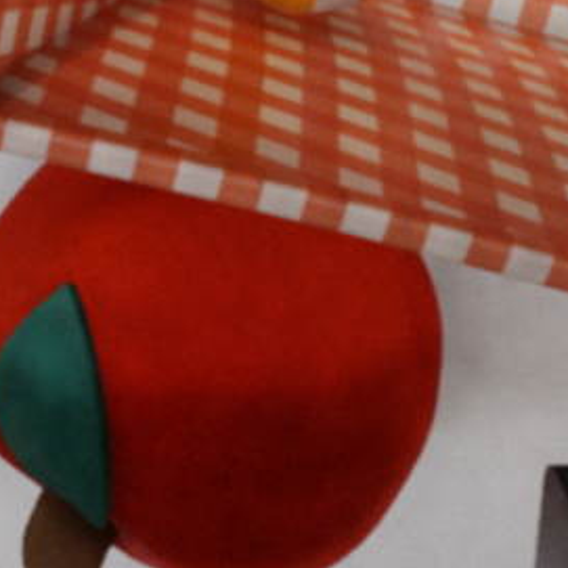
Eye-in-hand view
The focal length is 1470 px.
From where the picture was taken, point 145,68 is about 19.7 centimetres away.
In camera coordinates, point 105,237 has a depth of 21.6 centimetres.
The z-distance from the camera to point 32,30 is 18.8 centimetres.
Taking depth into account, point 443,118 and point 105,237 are 5.2 centimetres apart.
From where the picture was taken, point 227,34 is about 21.7 centimetres away.
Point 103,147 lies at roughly 17.5 centimetres from the camera.
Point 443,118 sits 21.1 centimetres from the camera.
